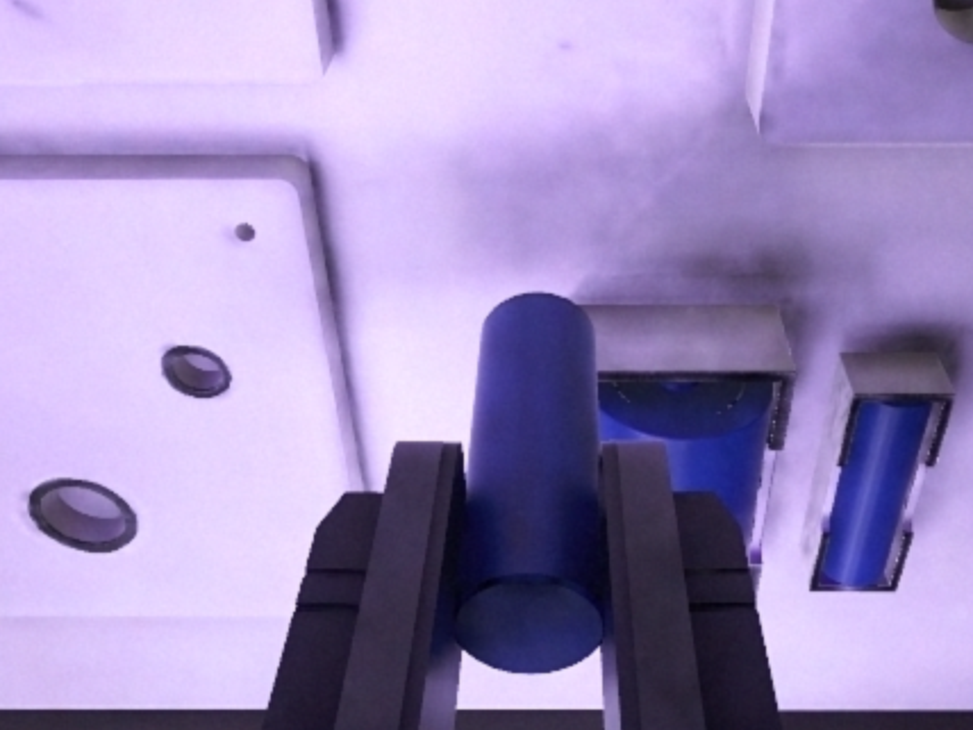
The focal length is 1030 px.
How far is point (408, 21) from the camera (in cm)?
15.7
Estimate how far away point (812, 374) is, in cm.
19.9
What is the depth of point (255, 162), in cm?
16.9
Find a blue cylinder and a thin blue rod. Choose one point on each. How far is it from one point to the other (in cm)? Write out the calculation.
Blue cylinder: at (549, 537), depth: about 10.3 cm
Thin blue rod: at (867, 542), depth: about 20.8 cm
Offset in the image plane: about 6.6 cm
Depth offset = 20.8 - 10.3 = 10.5 cm
Total distance = sqrt(offset in the image plane^2 + depth offset^2) = sqrt(6.6^2 + 10.5^2) = 12.4 cm
